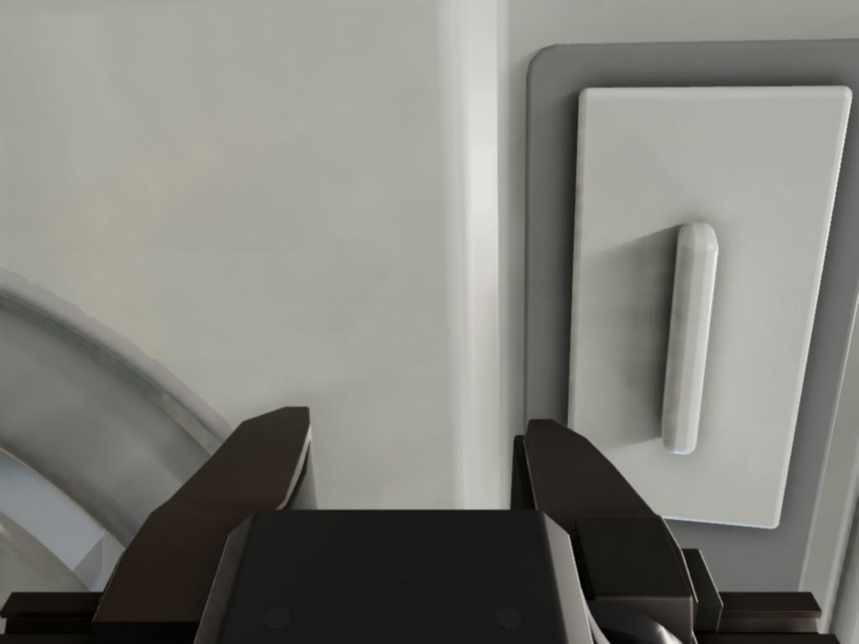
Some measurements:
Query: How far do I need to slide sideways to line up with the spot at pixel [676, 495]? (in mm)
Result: Right by 61 millimetres.
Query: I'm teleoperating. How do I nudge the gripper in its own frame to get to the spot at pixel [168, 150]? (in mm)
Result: Left by 52 millimetres, up by 36 millimetres, forward by 53 millimetres.
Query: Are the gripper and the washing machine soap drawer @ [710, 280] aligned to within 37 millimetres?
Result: No.
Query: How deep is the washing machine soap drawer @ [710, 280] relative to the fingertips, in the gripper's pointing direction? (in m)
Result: 0.029 metres.
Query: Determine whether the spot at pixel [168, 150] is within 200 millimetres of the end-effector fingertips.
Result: Yes.
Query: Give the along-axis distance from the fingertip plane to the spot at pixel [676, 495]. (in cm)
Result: 3.8 centimetres.
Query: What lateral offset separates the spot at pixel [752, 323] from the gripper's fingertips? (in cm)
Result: Right by 7.0 centimetres.
